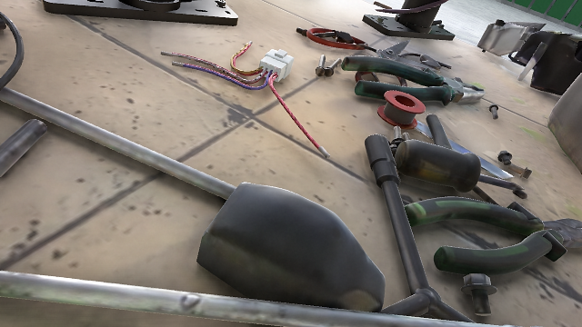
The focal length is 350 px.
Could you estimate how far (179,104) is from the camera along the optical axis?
266 mm

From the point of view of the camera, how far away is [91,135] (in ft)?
0.671

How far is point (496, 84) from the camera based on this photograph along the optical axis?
532 mm

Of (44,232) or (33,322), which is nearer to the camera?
(33,322)

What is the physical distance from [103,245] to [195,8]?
1.094 ft

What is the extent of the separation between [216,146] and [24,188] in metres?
0.108

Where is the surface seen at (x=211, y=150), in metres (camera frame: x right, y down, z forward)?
(-0.054, -0.009, 0.234)

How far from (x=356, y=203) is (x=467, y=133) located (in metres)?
0.201

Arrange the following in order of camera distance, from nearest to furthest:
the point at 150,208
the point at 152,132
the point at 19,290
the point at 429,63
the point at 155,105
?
the point at 19,290, the point at 150,208, the point at 152,132, the point at 155,105, the point at 429,63

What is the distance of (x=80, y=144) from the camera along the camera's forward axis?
8.13 inches

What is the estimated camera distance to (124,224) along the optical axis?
0.173m

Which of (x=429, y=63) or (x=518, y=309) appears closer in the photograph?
(x=518, y=309)

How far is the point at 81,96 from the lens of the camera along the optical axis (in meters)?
0.242

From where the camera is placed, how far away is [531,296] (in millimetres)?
207

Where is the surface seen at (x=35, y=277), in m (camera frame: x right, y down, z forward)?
(-0.096, 0.043, 0.130)

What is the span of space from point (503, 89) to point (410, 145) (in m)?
0.361

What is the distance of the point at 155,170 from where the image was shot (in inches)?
8.13
